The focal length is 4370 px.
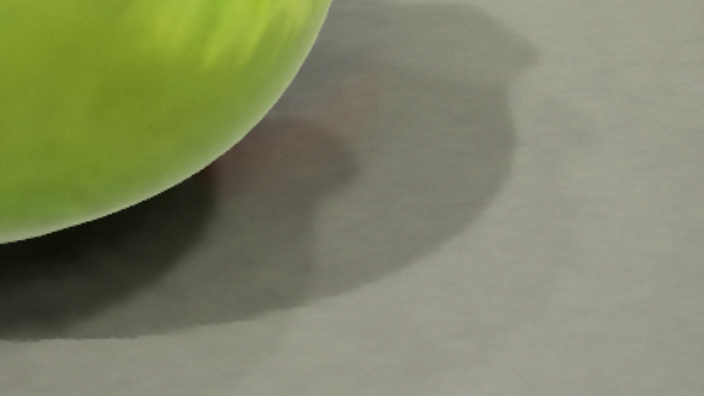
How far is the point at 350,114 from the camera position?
1031 millimetres

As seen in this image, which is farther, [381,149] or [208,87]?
[381,149]

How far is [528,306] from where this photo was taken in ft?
3.11

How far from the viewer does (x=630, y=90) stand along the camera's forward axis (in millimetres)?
1045

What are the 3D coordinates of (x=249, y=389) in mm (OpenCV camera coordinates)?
(-21, 40, 915)

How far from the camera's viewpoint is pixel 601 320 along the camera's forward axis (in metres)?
0.94

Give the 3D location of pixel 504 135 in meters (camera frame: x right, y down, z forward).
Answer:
(0.036, -0.015, 1.023)

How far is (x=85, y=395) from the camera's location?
912 mm

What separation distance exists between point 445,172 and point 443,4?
91 mm

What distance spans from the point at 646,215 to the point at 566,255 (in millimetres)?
27

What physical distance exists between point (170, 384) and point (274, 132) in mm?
120

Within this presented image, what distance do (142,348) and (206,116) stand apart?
2.02 inches

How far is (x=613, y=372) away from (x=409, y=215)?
3.22 inches

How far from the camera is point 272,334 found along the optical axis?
0.94 meters

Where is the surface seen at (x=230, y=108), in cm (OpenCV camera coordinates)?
(-2.6, -1.9, 93.1)

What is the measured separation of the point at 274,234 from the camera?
3.205 feet

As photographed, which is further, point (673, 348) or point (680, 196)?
point (680, 196)

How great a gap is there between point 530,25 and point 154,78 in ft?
0.63

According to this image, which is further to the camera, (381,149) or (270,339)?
(381,149)

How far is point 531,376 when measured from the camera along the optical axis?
923 mm

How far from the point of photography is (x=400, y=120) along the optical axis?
102.9 centimetres
